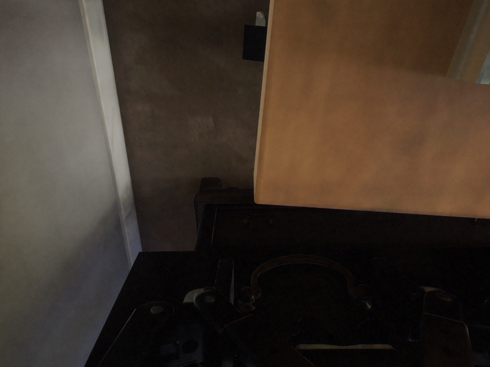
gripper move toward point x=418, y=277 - right 74 millimeters; down 10 millimeters; forward 9 millimeters
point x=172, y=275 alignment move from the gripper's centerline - left 75 millimeters; down 10 millimeters
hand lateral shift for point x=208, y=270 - left 53 millimeters
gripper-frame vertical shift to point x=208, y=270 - down 9 millimeters
